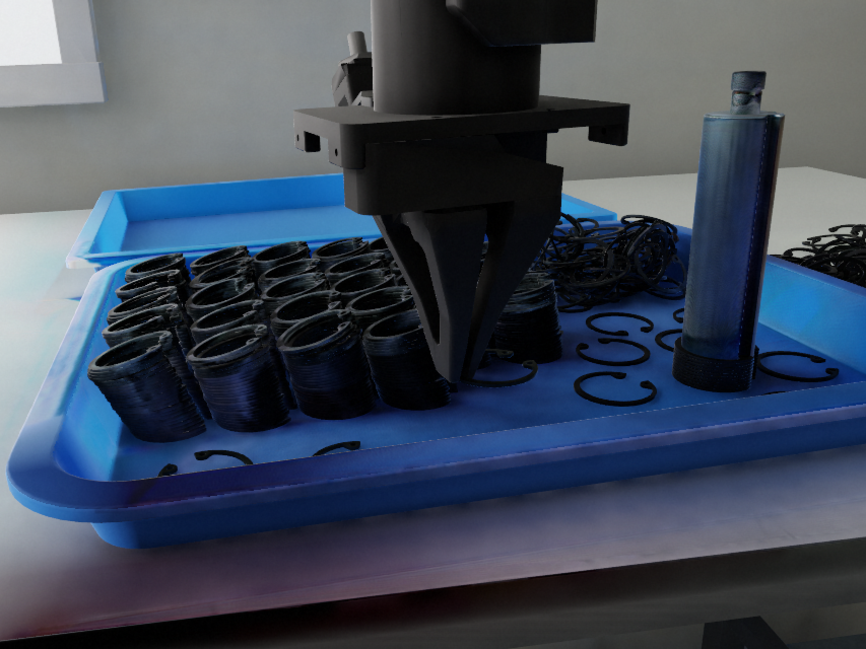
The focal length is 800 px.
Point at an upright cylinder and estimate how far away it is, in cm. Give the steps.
Position in the image: (732, 281)
Endpoints: (714, 357), (749, 71)
Size in pixels = sqrt((749 - 714)^2 + (357 - 71)^2) = 288 px
Actual size ≈ 12.1 cm
Distance = focal length * actual size / size in pixels = 800 * 12.1 / 288 = 33.6 cm
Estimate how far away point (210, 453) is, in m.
0.317
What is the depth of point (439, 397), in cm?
35.2
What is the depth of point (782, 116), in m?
0.323
